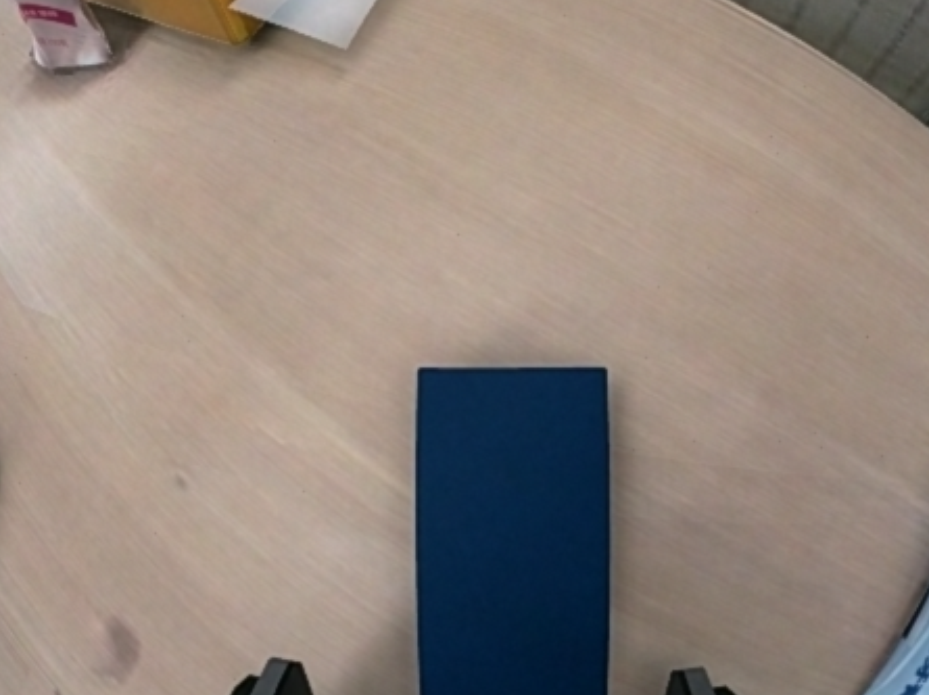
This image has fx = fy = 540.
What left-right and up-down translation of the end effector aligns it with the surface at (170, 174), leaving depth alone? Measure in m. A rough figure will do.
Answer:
left by 0.15, up by 0.13
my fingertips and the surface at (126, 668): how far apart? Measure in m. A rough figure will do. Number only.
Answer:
0.16
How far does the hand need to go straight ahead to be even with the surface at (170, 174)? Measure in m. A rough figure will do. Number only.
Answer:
0.12
